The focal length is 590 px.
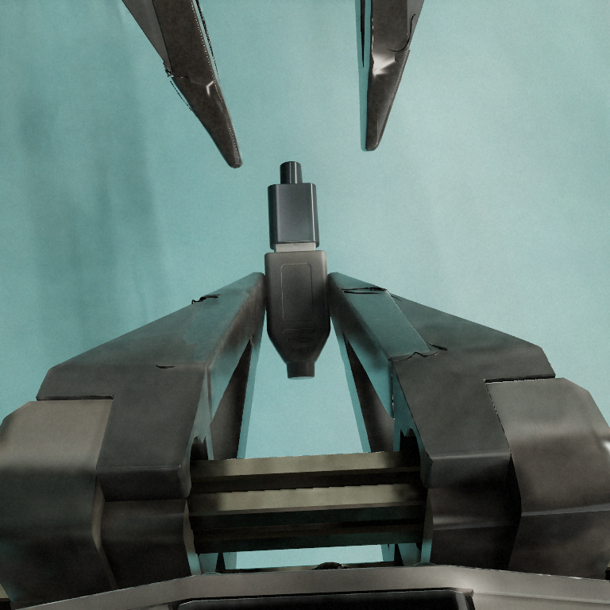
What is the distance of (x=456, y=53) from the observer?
307mm

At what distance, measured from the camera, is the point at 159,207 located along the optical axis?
237 mm

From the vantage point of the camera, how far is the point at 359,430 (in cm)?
13.9

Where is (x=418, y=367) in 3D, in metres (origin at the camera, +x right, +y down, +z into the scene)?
(0.018, 0.010, 0.092)

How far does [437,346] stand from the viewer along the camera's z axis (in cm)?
9.7

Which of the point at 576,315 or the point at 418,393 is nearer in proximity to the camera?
the point at 418,393

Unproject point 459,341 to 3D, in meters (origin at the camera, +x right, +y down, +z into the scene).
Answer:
(0.026, 0.006, 0.099)

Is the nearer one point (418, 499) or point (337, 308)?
point (418, 499)

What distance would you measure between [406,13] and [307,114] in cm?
12.3

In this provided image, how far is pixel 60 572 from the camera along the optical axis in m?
0.080

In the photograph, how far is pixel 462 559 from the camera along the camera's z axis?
3.31 inches

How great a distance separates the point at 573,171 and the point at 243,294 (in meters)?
0.239

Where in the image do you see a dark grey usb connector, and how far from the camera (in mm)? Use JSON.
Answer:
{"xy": [302, 336], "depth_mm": 159}

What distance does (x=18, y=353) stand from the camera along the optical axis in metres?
0.208

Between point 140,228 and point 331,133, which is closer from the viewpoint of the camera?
point 140,228

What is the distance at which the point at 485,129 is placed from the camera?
29.9 cm

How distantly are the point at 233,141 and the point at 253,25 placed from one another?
0.452 ft

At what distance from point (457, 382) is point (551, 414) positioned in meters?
0.014
